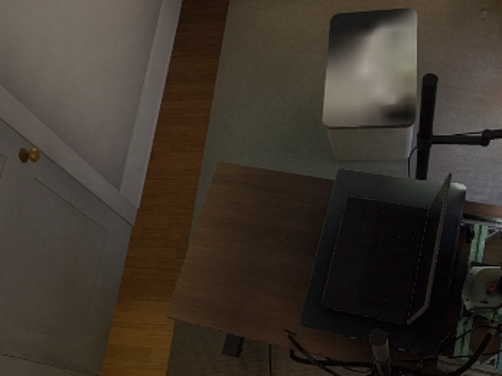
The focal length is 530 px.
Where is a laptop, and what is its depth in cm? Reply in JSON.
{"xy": [382, 275], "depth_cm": 148.9}
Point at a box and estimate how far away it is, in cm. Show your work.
Location: (370, 101)
Edge pixels: (369, 11), (369, 159)
Apparent size = 159 - 11 = 148 px
Physical size ≈ 71.4 cm
Distance = focal length · physical size / apparent size = 530 · 71.4 / 148 = 255.7 cm
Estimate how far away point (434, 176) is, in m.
2.57
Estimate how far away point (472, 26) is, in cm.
283.7
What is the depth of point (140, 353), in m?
2.56
